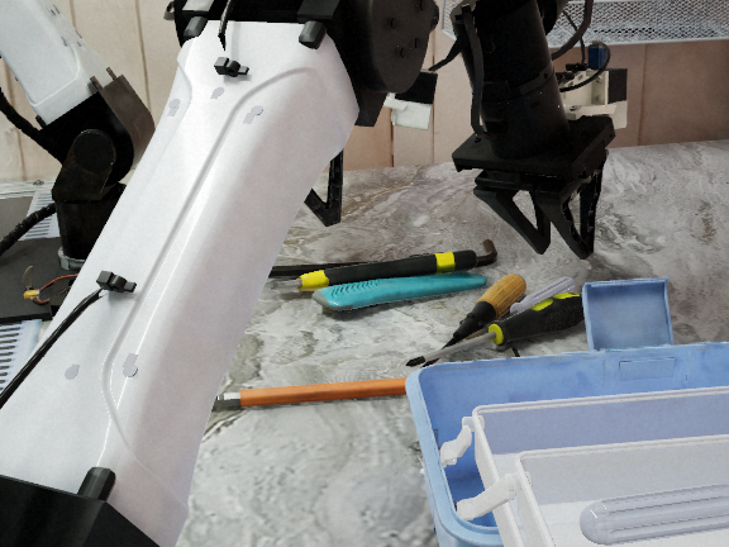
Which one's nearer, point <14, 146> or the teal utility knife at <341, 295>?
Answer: teal utility knife at <341, 295>
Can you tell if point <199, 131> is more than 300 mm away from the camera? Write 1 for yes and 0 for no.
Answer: 1
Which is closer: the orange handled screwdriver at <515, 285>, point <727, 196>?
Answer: orange handled screwdriver at <515, 285>
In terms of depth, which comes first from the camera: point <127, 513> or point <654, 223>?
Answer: point <127, 513>
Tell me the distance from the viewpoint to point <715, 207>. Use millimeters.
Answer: 990
